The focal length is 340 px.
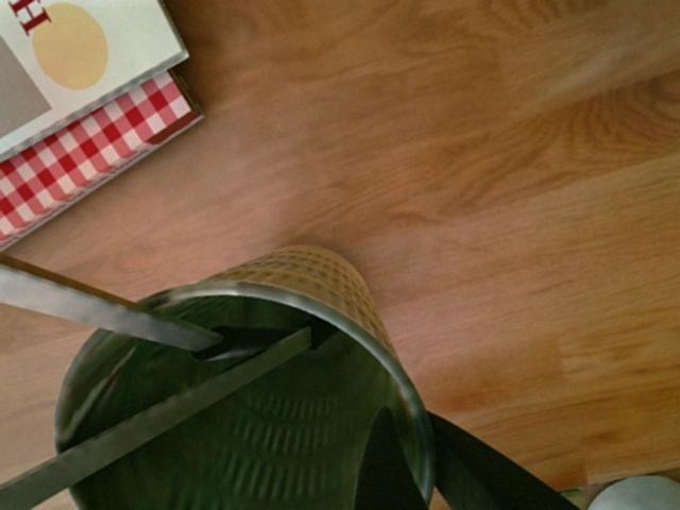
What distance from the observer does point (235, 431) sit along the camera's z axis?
0.605 feet

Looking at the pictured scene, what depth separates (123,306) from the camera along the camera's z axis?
86mm

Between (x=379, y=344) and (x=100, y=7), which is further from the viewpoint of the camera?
(x=100, y=7)

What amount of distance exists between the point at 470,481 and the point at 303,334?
0.108 metres

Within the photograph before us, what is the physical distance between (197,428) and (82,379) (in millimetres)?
78

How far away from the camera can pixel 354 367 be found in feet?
0.732

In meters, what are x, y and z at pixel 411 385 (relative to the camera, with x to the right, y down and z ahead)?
(0.021, 0.039, 0.100)

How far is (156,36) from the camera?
19.1 cm

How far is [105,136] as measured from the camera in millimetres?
216

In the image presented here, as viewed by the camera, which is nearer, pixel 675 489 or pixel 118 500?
pixel 118 500

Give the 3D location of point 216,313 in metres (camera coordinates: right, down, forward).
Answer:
(-0.074, 0.035, 0.202)

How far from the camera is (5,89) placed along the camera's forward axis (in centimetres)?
20.2

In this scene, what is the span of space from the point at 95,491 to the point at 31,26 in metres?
0.245

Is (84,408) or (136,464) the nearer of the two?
(84,408)

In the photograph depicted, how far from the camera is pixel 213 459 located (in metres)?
0.166

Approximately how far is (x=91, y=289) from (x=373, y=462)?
84mm

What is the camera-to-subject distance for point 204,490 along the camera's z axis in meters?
0.153
